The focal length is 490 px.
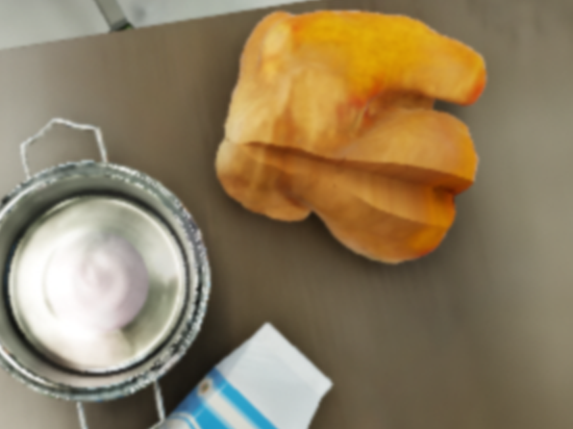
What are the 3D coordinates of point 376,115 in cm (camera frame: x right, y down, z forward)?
(3.4, -4.1, 23.0)

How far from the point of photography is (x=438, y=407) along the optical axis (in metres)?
0.250

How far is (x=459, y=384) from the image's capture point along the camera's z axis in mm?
255

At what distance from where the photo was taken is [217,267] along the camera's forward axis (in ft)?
0.772

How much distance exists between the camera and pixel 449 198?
234mm

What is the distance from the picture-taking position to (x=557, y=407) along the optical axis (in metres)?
0.265

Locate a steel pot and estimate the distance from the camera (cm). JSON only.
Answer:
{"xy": [128, 298], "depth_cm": 22.0}

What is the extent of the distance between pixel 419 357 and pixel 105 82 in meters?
0.203

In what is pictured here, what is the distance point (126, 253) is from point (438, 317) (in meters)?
0.153

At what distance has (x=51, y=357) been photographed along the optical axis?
205mm

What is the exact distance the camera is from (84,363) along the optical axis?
20.9 cm

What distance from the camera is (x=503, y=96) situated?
28.9cm

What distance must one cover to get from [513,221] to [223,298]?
0.485 ft

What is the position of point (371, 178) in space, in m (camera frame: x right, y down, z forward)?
(0.032, -0.015, 0.227)

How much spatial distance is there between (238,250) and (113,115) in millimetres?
91

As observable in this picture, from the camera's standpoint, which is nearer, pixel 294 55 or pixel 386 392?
pixel 294 55
